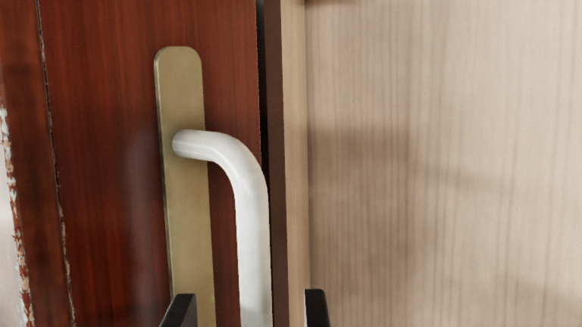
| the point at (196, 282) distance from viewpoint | 18.2 centimeters. |
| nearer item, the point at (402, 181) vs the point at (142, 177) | The point at (142, 177). |
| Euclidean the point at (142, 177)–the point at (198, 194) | 2.1 centimeters. |
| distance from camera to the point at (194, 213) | 17.7 centimeters. |
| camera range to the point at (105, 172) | 15.5 centimeters. |
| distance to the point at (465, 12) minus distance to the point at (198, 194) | 5.6 centimeters. |
